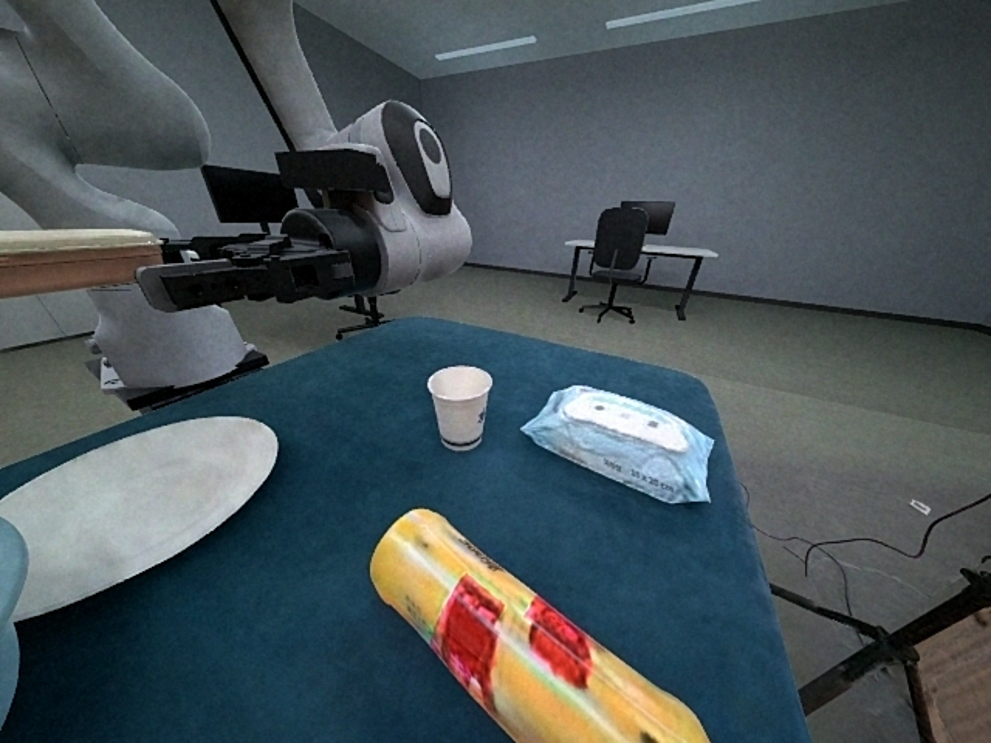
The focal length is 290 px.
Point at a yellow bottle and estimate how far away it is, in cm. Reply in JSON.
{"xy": [533, 703], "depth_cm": 13.6}
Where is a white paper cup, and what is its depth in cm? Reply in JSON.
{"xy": [460, 386], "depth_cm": 37.3}
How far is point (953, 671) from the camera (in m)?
0.636
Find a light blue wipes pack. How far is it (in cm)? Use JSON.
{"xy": [617, 449], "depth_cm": 31.6}
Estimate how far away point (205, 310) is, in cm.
44.3
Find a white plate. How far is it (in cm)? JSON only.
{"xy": [175, 500], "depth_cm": 27.5}
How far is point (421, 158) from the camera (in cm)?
29.1
